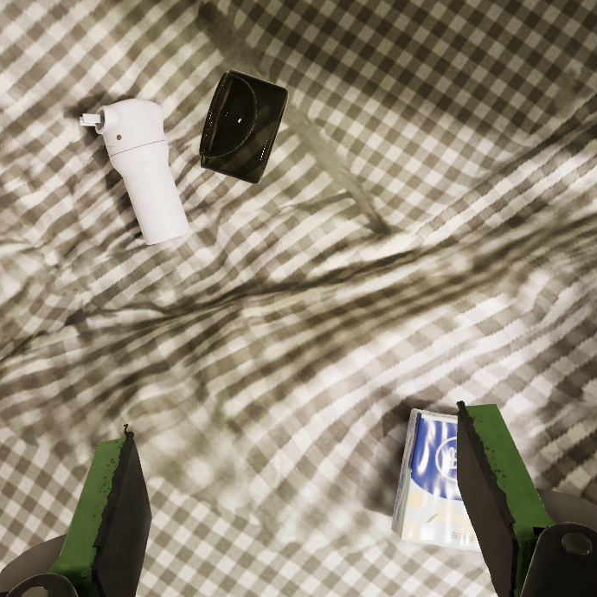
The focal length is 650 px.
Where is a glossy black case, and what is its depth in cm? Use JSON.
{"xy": [246, 148], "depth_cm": 47.1}
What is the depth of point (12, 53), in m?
0.459
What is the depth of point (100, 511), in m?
0.123
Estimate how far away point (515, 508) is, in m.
0.118
